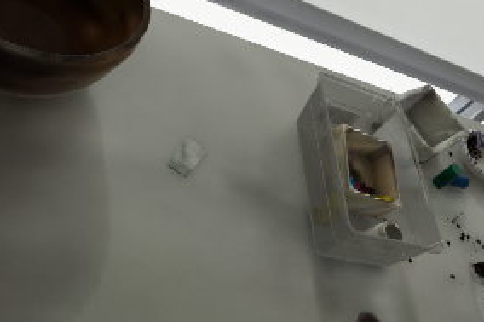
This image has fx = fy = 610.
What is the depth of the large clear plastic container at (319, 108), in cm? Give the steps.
Actual span ≈ 35.0 cm
Edges: (333, 75), (384, 265)
Span in the image = √((384 - 333)² + (265 - 75)²) = 197 px
Depth = focal length · actual span / span in the image = 610 · 35.0 / 197 = 108.4 cm
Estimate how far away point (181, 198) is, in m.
0.904
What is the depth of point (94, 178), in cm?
83.9
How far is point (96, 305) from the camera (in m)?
0.738
